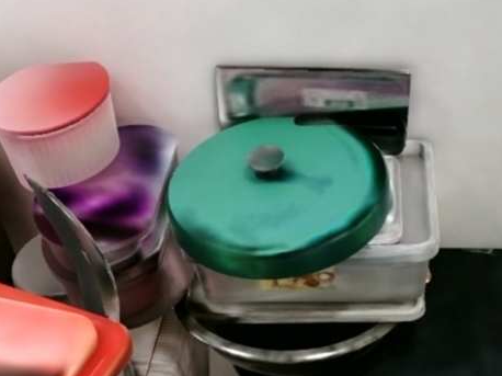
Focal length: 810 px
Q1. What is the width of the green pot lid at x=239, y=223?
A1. About 36 cm.

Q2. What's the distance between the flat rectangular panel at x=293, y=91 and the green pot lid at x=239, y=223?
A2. About 29 cm.

